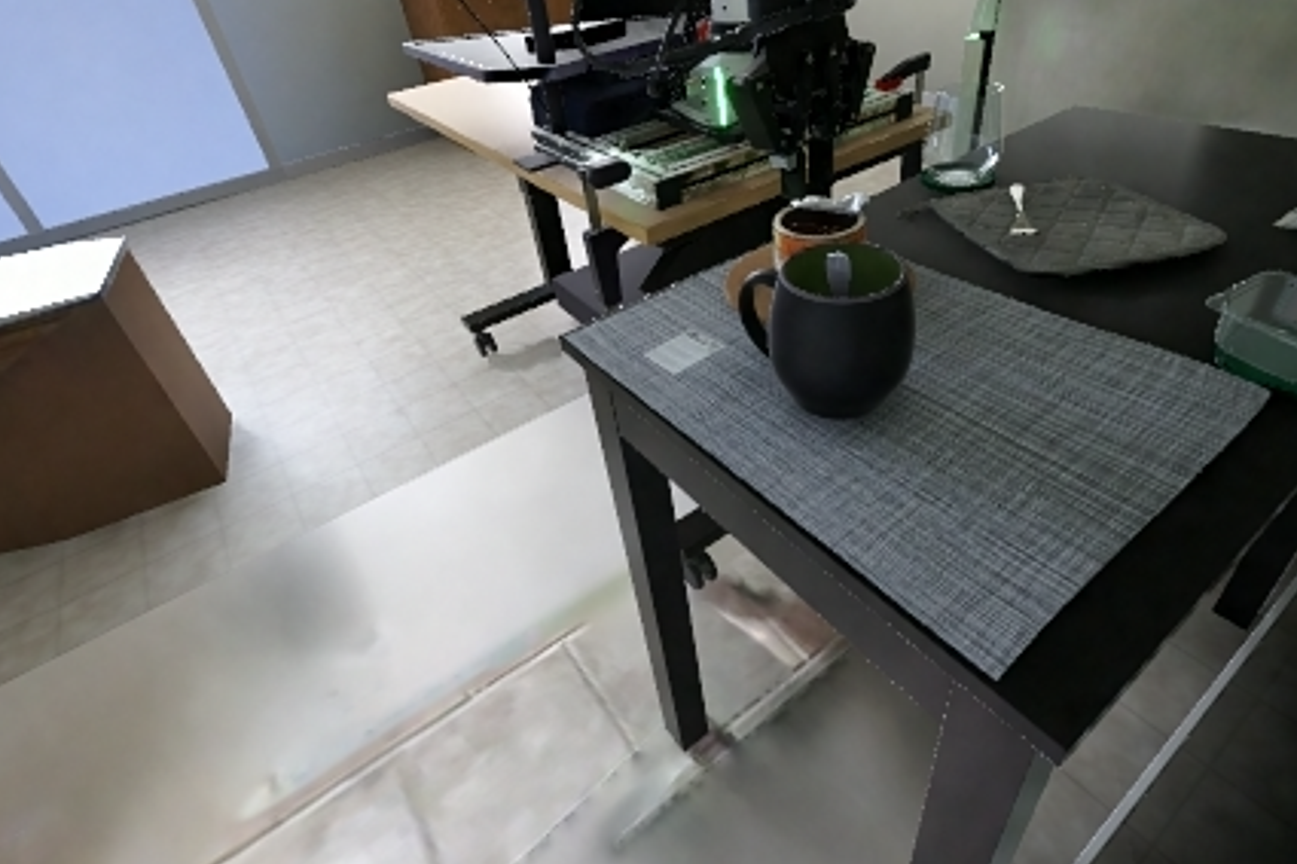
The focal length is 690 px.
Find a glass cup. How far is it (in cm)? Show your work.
Position in the image: (965, 160)
Opposite edges: (962, 82), (962, 185)
Apparent size = 185 - 82 = 103 px
Physical size ~ 12.7 cm
Depth = focal length * physical size / apparent size = 690 * 12.7 / 103 = 85.1 cm
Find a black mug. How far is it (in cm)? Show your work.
Position in the image: (828, 373)
Opposite edges: (802, 250), (879, 405)
Apparent size = sqrt((879 - 802)**2 + (405 - 250)**2) = 173 px
Physical size ~ 12.7 cm
Depth = focal length * physical size / apparent size = 690 * 12.7 / 173 = 50.7 cm
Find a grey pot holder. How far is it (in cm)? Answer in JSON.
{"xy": [1106, 233], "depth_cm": 68.0}
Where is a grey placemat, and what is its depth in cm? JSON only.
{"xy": [984, 511], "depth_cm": 43.3}
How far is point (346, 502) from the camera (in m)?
1.60
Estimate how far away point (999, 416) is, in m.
0.50
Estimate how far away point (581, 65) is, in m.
1.06
